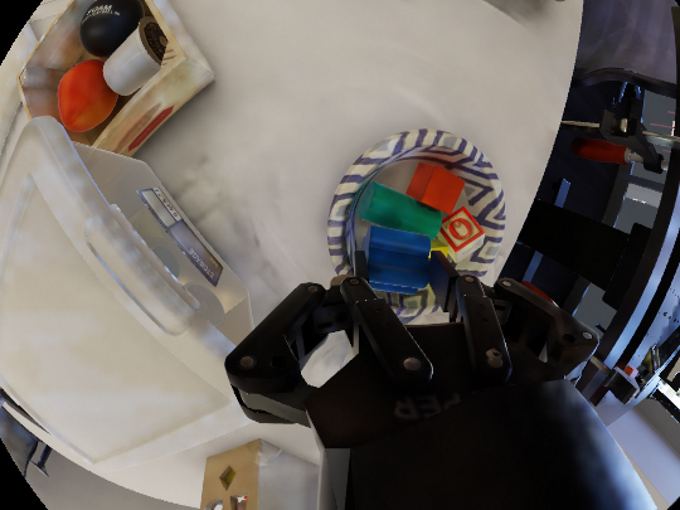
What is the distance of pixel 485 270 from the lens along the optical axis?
21.9cm

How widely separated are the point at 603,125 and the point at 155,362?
377 mm

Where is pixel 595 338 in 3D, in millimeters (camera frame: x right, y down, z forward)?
(96, 32, 70)

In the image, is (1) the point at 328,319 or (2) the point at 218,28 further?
(2) the point at 218,28

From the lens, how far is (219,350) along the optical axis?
117mm

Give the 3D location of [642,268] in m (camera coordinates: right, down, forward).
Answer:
(0.241, 0.012, 0.126)

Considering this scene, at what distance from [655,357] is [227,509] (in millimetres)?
567

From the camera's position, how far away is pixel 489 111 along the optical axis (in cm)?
20.2

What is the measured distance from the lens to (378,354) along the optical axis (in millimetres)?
79

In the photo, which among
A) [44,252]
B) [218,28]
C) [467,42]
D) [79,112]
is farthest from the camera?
[467,42]

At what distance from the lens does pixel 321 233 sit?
0.749 ft

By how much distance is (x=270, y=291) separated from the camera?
24.3 cm

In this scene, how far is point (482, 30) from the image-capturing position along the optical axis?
0.170 metres

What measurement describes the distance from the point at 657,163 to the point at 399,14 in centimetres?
29.3

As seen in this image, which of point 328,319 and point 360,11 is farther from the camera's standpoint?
point 360,11

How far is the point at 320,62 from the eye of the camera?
0.175 metres

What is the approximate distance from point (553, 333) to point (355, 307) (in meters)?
0.078
